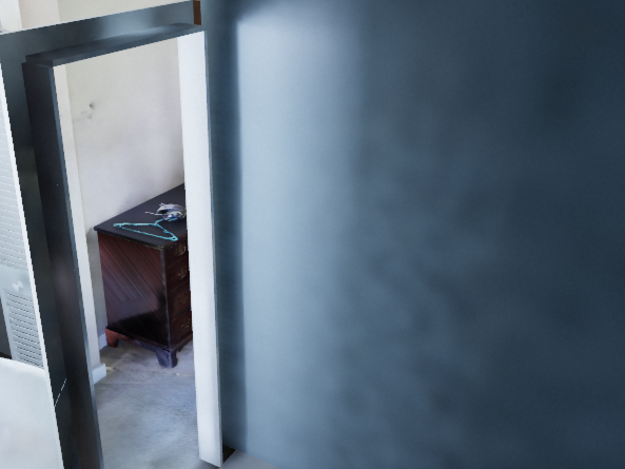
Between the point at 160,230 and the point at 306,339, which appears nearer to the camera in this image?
the point at 306,339

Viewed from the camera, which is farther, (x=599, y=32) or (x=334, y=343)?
(x=334, y=343)

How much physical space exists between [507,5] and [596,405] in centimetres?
140.5

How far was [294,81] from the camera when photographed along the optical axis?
2713 mm

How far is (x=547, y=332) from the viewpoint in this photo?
101.87 inches

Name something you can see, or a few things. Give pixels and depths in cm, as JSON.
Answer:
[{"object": "dresser drawer", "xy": [181, 246], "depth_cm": 408.2}]

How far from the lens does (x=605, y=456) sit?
265.6 cm

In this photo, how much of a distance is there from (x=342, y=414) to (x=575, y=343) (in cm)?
110.1

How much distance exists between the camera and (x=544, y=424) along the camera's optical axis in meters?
2.730

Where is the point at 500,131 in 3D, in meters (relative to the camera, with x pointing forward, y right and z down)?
(2.407, 0.611, -0.337)

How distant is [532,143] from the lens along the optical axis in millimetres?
2370

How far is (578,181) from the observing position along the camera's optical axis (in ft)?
7.691

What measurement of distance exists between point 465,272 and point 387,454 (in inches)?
38.64

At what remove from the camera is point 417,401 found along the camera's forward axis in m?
2.977

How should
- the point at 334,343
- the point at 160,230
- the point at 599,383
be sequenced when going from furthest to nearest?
the point at 160,230 > the point at 334,343 > the point at 599,383

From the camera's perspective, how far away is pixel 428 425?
9.831 feet

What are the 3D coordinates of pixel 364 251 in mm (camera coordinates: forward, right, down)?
(2838, 199, 65)

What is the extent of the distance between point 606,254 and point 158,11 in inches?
67.79
